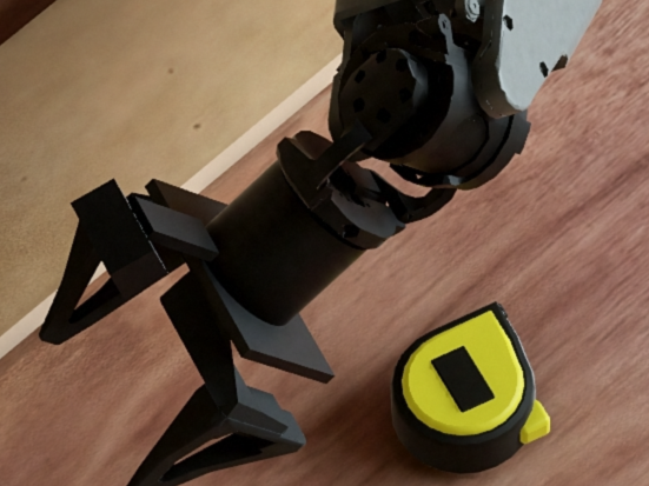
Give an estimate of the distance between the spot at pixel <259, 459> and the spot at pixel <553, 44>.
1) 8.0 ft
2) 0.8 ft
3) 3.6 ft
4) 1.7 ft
2)
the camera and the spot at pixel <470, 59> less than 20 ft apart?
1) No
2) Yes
2)
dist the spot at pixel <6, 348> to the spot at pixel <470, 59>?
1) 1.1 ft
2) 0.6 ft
1)
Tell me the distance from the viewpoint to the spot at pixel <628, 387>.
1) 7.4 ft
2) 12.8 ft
1)
